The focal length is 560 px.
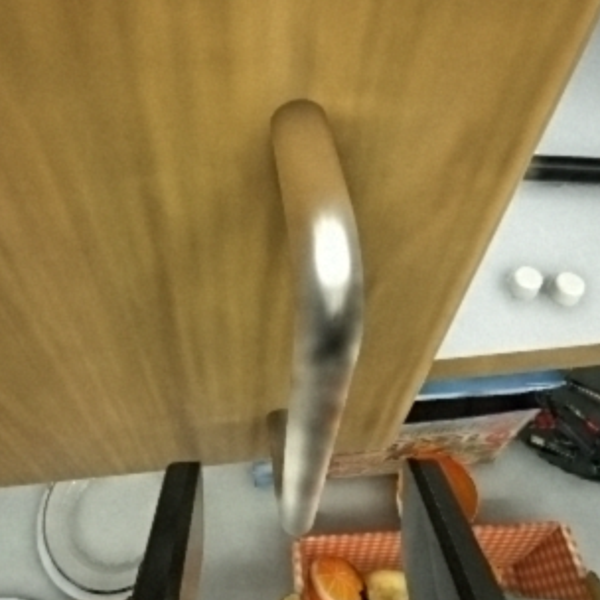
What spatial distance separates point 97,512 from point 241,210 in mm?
647

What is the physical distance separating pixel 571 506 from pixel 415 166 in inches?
27.95

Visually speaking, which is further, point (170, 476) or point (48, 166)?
point (170, 476)

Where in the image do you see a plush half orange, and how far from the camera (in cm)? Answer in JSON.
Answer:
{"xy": [328, 581], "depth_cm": 55.3}

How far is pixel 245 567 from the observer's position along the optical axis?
63.2cm

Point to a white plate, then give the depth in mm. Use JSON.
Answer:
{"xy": [50, 571], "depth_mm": 602}

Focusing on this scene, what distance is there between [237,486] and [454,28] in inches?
26.06

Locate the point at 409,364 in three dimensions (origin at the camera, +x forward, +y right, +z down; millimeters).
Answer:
(144, 27, 15)

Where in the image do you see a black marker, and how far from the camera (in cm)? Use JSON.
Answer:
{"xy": [583, 166], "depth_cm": 23.5}

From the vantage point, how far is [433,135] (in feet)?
0.264

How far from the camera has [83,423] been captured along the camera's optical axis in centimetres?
14.7

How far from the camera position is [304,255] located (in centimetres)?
6.1

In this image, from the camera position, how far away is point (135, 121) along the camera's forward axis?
7.0cm

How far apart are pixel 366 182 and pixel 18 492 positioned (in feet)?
2.295

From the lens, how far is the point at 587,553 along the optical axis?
26.11 inches

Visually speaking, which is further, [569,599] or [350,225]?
[569,599]

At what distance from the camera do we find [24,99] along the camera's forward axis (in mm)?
65

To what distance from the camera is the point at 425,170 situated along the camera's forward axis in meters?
0.086

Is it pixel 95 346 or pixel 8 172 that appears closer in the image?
pixel 8 172

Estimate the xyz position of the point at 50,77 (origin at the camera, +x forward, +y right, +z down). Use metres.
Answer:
(0.063, -0.030, -0.027)
